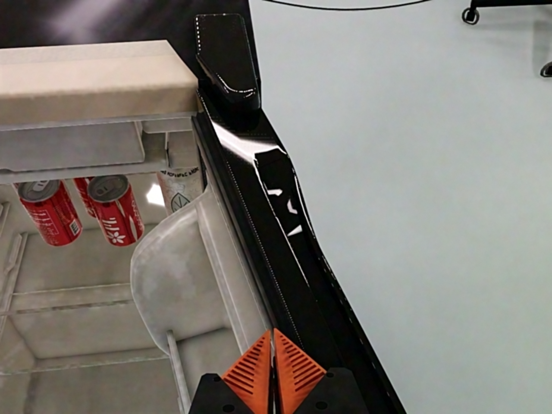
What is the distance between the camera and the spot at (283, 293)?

Maybe 21.0 cm.

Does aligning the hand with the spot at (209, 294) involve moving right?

no

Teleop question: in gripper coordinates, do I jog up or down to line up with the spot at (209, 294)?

Shift down.

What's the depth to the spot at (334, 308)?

The depth is 23.7 cm.

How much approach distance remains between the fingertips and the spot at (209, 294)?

About 15.5 cm, forward only.

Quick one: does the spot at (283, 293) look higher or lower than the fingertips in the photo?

The spot at (283, 293) is higher in the photo.

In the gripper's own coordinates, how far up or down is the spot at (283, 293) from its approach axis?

You'd move 2.2 cm up.

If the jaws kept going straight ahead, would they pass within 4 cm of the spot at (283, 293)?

yes

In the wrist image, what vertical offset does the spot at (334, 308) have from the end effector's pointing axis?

0.4 cm up in the wrist view.

